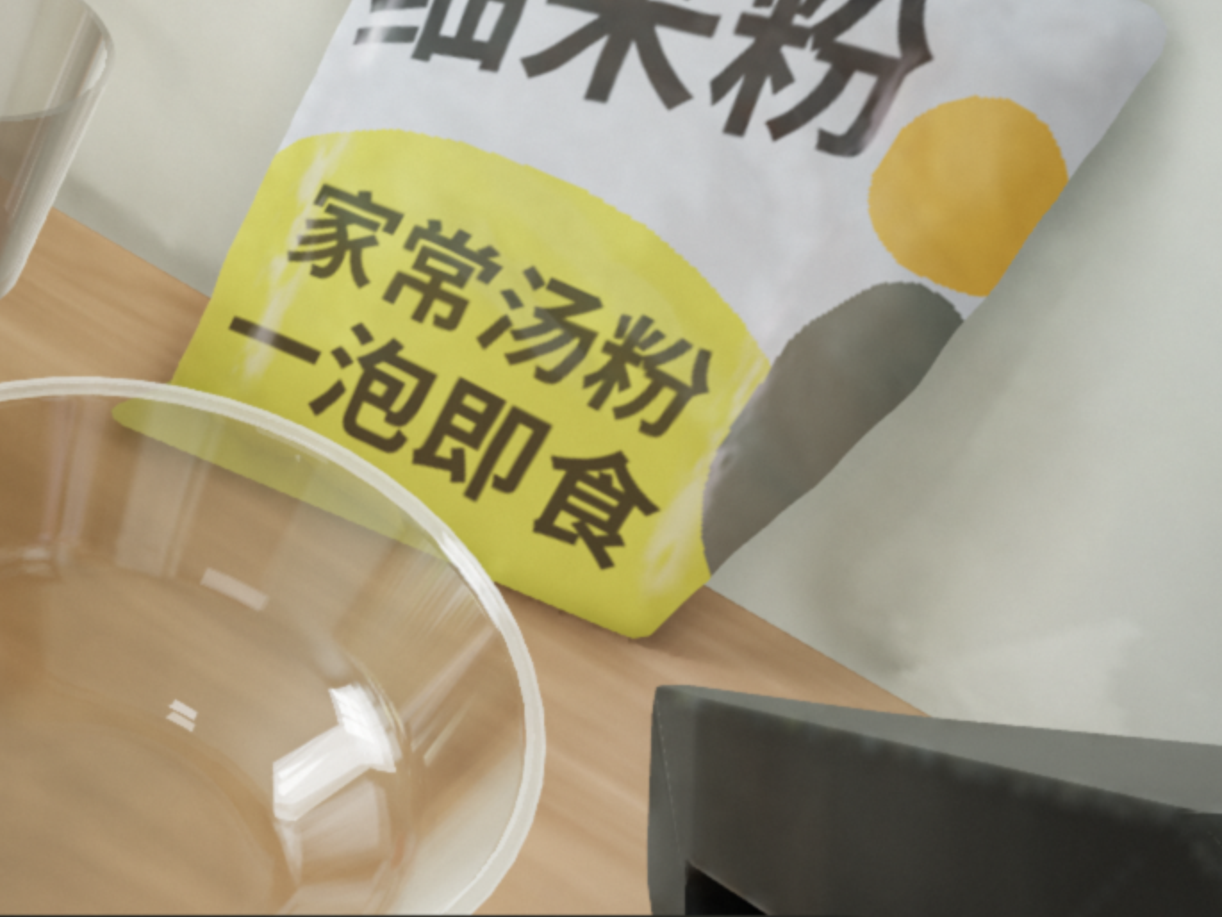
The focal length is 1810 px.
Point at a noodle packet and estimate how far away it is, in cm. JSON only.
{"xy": [539, 186], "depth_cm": 36.1}
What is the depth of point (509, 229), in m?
0.36
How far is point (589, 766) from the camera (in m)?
0.36
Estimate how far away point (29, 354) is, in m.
0.41
